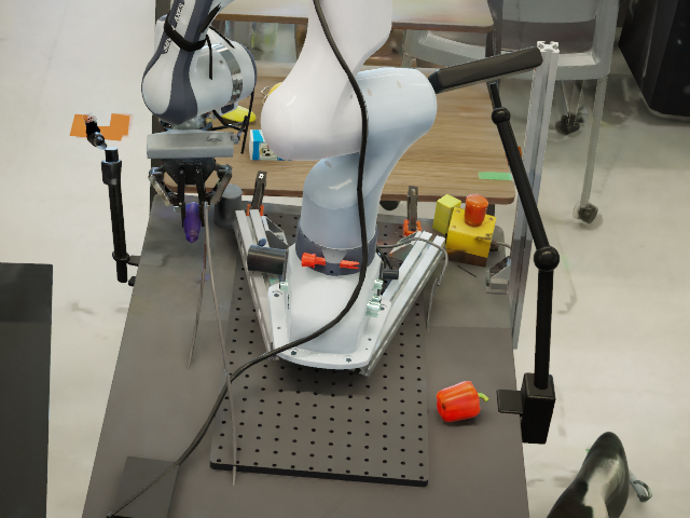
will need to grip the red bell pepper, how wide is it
0.07 m
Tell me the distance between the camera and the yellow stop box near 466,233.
2.52 m
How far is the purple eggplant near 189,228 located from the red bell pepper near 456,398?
0.55 m
